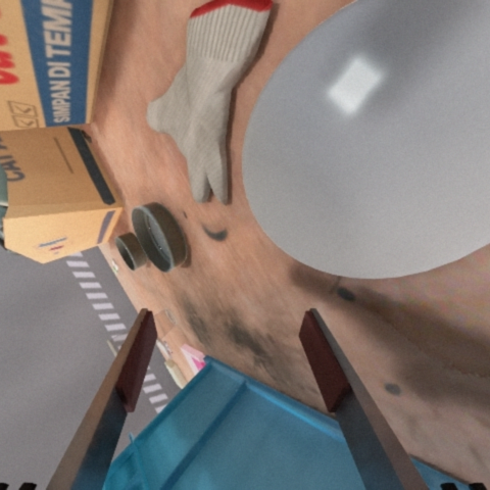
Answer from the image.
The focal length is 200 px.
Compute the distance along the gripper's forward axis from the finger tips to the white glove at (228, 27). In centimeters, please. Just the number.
8.6
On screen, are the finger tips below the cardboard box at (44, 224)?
yes
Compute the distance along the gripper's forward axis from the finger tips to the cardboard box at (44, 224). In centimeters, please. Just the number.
25.8
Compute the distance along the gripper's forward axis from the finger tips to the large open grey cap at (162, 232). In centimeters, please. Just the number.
16.7
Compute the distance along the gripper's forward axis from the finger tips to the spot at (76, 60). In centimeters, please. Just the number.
22.7
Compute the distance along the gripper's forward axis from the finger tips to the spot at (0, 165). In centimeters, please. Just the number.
25.8
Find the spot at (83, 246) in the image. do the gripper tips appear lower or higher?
lower
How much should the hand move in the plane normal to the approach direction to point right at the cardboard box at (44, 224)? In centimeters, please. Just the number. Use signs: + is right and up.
-33.5, -4.2
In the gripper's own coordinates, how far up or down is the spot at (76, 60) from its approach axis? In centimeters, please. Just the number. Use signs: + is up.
18.1
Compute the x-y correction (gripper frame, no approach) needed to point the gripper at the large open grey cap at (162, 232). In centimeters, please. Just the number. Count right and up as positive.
-8.6, -1.6
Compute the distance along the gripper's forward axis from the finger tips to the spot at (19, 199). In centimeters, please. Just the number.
23.6
